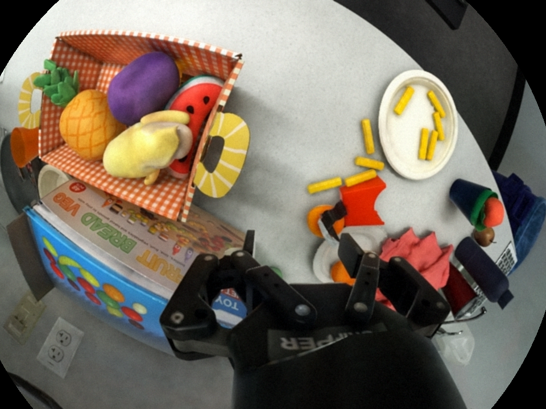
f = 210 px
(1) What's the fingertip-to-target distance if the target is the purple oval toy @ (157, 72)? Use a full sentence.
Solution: Right now, the purple oval toy @ (157, 72) is 204 mm from the gripper tips.
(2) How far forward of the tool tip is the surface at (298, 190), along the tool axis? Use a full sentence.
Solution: Along the tool axis, the surface at (298, 190) sits beyond the tool tip by 142 mm.
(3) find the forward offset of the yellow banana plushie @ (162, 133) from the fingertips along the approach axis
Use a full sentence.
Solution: In the pointing direction, the distance still to close between the jaws and the yellow banana plushie @ (162, 133) is 14 mm.
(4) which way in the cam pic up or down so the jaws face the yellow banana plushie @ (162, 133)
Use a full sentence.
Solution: To point straight at the yellow banana plushie @ (162, 133), the robot's hand shifts in its camera picture up.
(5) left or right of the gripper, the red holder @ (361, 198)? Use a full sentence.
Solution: Compared with the jaws, the red holder @ (361, 198) is off to the right.
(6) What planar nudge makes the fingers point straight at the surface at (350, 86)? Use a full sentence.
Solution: For the TCP to aim directly at the surface at (350, 86), the required in-plane correction is 88 mm right and 167 mm up.
